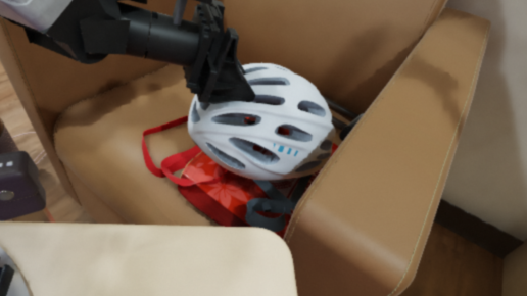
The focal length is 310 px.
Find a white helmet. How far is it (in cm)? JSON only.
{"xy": [297, 115], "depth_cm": 42.7}
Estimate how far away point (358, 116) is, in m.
0.748
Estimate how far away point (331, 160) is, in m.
0.312
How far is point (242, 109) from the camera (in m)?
0.421
